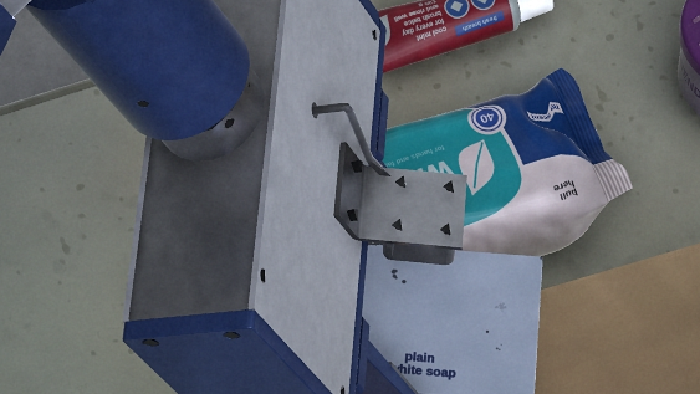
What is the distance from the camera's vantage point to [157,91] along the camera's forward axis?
2.704 ft

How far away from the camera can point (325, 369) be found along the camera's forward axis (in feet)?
2.898

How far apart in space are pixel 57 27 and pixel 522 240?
39.8 centimetres

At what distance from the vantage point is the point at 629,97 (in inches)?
48.37

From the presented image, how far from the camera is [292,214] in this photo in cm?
87.1

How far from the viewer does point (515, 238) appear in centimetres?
115.2

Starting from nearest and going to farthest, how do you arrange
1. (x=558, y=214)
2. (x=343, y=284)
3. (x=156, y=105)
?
1. (x=156, y=105)
2. (x=343, y=284)
3. (x=558, y=214)

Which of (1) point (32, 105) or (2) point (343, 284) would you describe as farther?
(1) point (32, 105)

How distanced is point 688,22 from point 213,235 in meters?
0.396

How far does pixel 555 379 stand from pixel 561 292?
36 millimetres

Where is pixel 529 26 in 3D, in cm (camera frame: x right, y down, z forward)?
(8.0, -7.6, 124.5)

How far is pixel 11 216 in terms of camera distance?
1.200 m

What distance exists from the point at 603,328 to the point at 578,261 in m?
0.136

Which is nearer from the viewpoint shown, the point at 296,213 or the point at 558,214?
the point at 296,213

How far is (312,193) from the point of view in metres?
0.889

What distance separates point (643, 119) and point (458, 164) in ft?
0.372

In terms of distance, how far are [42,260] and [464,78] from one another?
0.202 metres

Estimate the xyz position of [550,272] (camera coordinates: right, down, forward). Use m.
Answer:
(0.085, 0.032, 1.188)

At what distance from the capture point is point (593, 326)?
3.469 ft

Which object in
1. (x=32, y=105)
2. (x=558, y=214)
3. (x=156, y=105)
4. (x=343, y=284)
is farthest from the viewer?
(x=32, y=105)

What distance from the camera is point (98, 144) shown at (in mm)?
1216

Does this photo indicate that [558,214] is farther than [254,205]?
Yes

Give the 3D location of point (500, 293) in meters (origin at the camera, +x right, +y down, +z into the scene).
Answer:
(0.054, 0.035, 1.005)
